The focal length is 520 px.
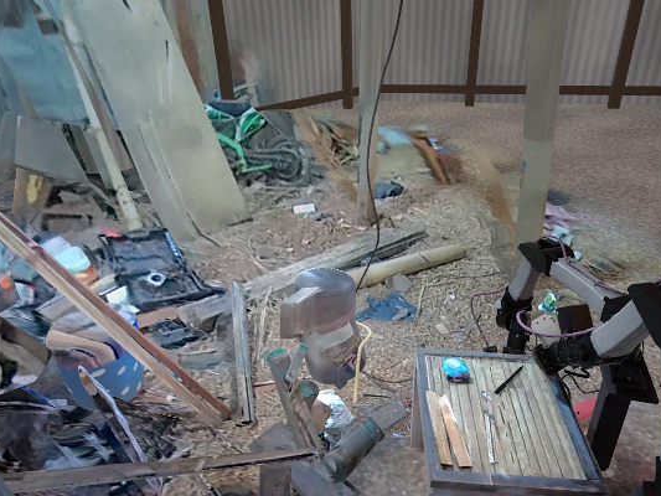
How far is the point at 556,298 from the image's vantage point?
6.565 ft

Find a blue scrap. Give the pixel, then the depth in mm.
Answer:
[390, 305], 2123 mm

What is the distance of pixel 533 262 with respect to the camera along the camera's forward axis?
147.7 centimetres

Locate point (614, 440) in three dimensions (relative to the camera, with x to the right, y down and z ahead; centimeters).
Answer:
(74.1, 50.1, 137.8)

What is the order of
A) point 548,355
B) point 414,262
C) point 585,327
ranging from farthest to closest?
point 414,262 → point 548,355 → point 585,327

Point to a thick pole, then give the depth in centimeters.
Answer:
(386,269), 225.4 centimeters

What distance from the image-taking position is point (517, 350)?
5.324 feet

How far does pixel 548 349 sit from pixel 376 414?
595mm

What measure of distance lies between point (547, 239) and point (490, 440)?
0.656 meters

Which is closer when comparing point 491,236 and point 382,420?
point 382,420

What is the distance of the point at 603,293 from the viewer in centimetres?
128.1

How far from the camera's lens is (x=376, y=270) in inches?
88.31

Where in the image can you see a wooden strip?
[453,434]

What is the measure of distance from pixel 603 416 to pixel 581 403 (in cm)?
25.9

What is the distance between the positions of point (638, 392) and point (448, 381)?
421mm

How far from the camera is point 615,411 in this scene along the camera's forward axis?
133.2 cm

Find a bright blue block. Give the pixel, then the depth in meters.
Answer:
(453, 365), 1.300 meters

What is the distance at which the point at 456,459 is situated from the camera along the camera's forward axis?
3.549 feet

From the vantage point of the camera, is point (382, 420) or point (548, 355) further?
point (382, 420)

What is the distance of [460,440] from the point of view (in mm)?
1123

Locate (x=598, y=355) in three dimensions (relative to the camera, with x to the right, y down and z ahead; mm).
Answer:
(516, 206, 1016)
